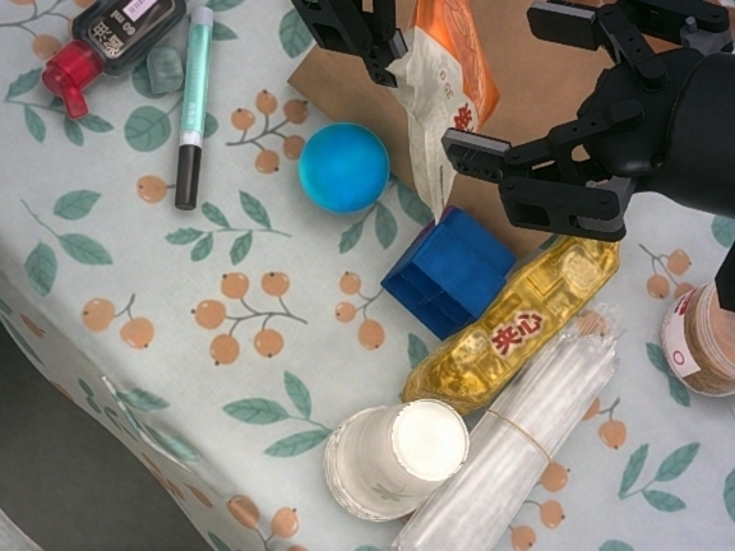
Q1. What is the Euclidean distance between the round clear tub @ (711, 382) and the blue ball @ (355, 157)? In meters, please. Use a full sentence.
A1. From the round clear tub @ (711, 382) to the blue ball @ (355, 157) it is 0.313 meters.

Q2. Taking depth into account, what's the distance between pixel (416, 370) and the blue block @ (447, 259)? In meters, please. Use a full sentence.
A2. Going straight from pixel (416, 370) to the blue block @ (447, 259) covers 0.080 meters.

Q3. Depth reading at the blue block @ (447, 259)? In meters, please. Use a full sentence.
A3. The z-distance from the camera to the blue block @ (447, 259) is 1.056 meters.

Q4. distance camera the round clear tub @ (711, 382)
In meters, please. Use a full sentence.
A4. The distance between the lens and the round clear tub @ (711, 382) is 1.135 meters.

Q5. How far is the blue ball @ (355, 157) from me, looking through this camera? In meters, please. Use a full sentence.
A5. From the lens, the blue ball @ (355, 157) is about 1.055 meters away.

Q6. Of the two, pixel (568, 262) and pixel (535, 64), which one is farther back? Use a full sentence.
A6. Seen from the camera, of pixel (568, 262) and pixel (535, 64) the further one is pixel (568, 262).

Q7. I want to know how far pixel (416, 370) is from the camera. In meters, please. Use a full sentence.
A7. The estimated depth of pixel (416, 370) from the camera is 1.071 meters.

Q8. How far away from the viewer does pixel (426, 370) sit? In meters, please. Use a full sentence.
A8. The camera is separated from pixel (426, 370) by 1.043 meters.

